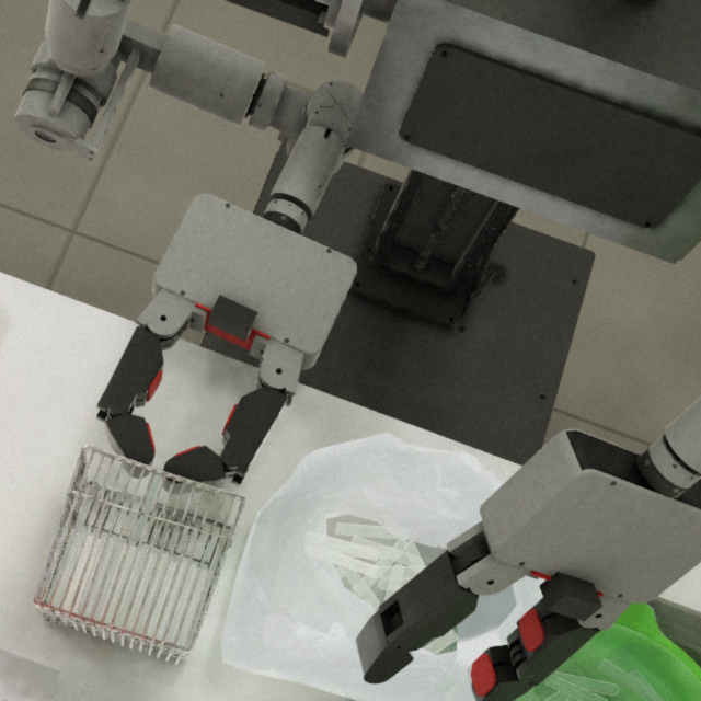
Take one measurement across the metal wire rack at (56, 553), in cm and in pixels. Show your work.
Real size ≈ 16.6 cm
Edge pixels: (108, 638), (165, 471)
Size in pixels = √((165 − 108)² + (638 − 471)²) = 176 px
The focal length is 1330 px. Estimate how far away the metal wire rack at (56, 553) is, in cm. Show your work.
Distance = focal length × real size / size in pixels = 1330 × 16.6 / 176 = 125.4 cm
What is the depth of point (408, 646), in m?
1.114
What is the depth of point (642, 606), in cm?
132.0
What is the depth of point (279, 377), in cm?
125.3
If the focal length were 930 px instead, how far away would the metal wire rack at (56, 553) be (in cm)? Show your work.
Distance = focal length × real size / size in pixels = 930 × 16.6 / 176 = 87.7 cm
